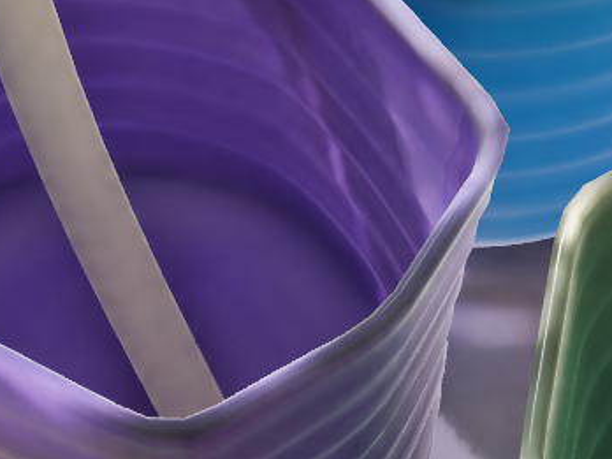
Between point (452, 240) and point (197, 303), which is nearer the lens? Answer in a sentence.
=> Point (452, 240) is closest.
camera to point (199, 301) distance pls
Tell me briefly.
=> Roughly 540 mm.
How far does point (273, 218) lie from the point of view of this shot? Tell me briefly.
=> About 546 mm.
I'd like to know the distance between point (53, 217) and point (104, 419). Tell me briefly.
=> Close to 96 mm.
